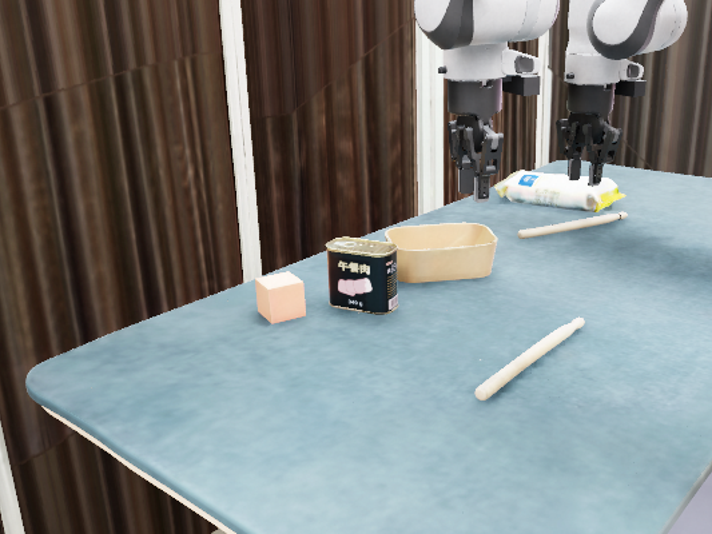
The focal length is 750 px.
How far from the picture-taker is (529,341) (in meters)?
0.925

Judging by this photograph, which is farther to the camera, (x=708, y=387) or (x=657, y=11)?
(x=657, y=11)

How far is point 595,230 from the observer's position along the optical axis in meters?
1.326

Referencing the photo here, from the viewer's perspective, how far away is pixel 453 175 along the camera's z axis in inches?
61.71

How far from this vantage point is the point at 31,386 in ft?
2.876

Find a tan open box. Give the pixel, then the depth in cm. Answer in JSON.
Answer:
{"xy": [449, 262], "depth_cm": 111.0}

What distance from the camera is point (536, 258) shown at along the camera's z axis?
1202 mm

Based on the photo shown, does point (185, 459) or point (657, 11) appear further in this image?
point (657, 11)

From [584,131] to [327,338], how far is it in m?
0.602

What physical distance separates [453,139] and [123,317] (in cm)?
56.8

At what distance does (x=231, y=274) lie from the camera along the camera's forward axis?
1249 millimetres

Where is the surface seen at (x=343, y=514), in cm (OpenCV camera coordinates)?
(-1.0, 20.9, 63.4)

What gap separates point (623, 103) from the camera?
1.809 meters

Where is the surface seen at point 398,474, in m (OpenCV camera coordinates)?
(0.039, 0.189, 0.682)

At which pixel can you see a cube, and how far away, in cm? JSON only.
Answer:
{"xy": [279, 289], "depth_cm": 99.4}

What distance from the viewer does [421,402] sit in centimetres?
79.9

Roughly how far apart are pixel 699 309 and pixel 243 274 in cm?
70.7

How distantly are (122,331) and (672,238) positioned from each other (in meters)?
0.902

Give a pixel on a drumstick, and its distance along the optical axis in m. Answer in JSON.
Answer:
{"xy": [500, 377], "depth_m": 0.813}

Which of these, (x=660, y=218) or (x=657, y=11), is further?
(x=660, y=218)

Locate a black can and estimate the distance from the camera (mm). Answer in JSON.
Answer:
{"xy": [361, 279], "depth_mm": 1011}
